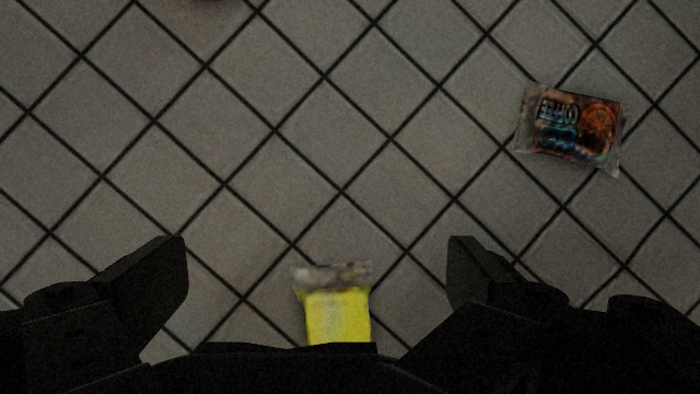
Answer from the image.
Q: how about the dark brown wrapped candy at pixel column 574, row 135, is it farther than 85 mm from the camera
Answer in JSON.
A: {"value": true}
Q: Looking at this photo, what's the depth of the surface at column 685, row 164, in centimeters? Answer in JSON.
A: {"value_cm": 22.0}
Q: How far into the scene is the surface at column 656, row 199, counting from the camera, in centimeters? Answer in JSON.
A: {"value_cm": 22.0}
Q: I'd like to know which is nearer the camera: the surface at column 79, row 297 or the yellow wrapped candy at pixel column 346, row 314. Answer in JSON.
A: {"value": "surface at column 79, row 297"}
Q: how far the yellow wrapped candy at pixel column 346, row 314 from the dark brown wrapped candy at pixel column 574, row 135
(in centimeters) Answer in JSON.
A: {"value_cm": 15.2}
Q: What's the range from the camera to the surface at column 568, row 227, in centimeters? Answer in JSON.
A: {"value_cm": 21.7}
